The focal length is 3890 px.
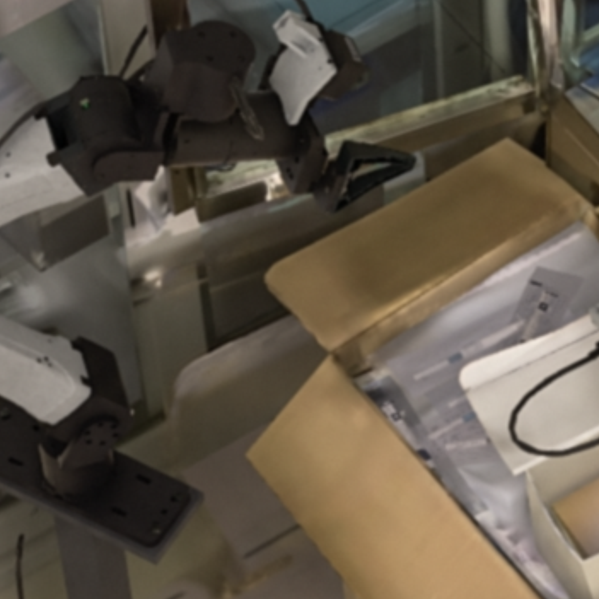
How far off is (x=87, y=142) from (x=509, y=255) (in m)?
0.585

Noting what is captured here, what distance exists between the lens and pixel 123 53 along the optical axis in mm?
3636

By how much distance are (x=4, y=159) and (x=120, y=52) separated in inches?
21.75

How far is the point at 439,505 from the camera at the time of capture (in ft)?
10.982

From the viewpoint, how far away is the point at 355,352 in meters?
3.469

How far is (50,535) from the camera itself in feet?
13.531

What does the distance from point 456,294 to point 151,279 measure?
49.2 cm

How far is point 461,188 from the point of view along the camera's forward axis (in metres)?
3.585

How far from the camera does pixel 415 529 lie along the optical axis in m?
3.356

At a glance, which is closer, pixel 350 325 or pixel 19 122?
pixel 19 122

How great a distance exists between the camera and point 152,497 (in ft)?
11.279

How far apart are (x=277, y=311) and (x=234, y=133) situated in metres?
0.975

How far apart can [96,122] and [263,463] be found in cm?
49.8

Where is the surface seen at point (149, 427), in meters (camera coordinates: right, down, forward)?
(-0.158, 0.135, 4.094)

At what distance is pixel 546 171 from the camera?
3.580 metres

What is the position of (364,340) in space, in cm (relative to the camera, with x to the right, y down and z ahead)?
(5.8, 3.7, 346.5)

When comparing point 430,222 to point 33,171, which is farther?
point 430,222

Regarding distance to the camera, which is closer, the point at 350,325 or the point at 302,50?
the point at 302,50

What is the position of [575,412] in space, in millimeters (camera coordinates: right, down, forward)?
(235, 96, 3310)

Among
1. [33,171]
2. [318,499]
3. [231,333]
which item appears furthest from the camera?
[231,333]

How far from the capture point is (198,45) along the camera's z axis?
3059mm

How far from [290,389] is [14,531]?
0.348 meters

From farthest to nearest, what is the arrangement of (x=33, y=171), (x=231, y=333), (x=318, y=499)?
(x=231, y=333), (x=318, y=499), (x=33, y=171)
